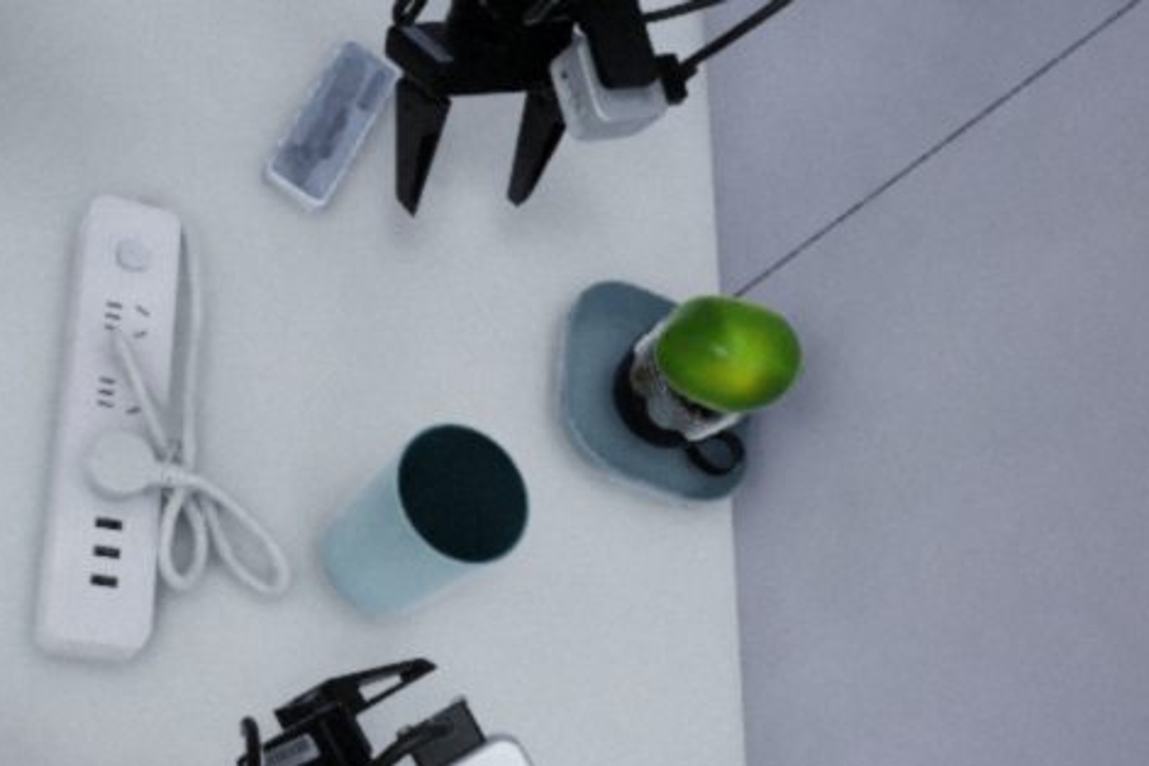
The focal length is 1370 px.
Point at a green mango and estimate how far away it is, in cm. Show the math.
Pixel: (698, 350)
Opposite edges: (666, 321), (793, 385)
Apparent size = sqrt((793 - 666)**2 + (385 - 321)**2) = 142 px
Actual size ~ 8.0 cm
Distance from the camera = focal length * actual size / apparent size = 1370 * 8.0 / 142 = 77.2 cm
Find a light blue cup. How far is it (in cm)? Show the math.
Pixel: (433, 518)
Opposite edges: (351, 604), (507, 449)
Apparent size = sqrt((507 - 351)**2 + (604 - 449)**2) = 220 px
Actual size ~ 11.5 cm
Distance from the camera = focal length * actual size / apparent size = 1370 * 11.5 / 220 = 71.6 cm
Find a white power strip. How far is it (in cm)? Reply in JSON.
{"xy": [101, 515], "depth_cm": 64.0}
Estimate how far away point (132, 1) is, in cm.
79.5
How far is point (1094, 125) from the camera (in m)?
0.656
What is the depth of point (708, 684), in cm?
79.3
